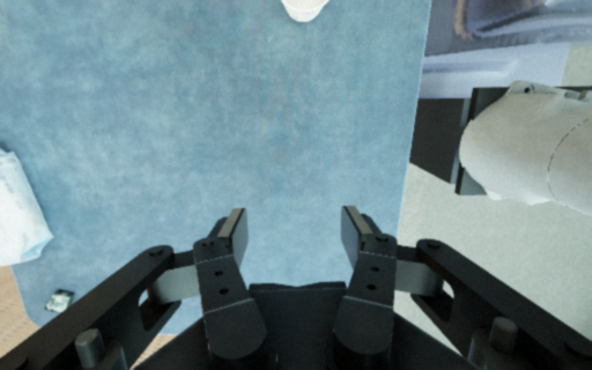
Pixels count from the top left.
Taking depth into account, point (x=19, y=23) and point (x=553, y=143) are 0.703 m apart.
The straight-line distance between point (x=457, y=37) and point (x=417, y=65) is 0.212 m.
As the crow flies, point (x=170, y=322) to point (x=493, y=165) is 0.630 m.
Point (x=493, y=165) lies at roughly 0.381 m from the camera.
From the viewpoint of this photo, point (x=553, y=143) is 0.297 m away.
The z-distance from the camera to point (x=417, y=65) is 0.402 m.
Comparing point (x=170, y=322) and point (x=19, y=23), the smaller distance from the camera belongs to point (x=19, y=23).
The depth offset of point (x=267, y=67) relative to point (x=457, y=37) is -0.125 m.
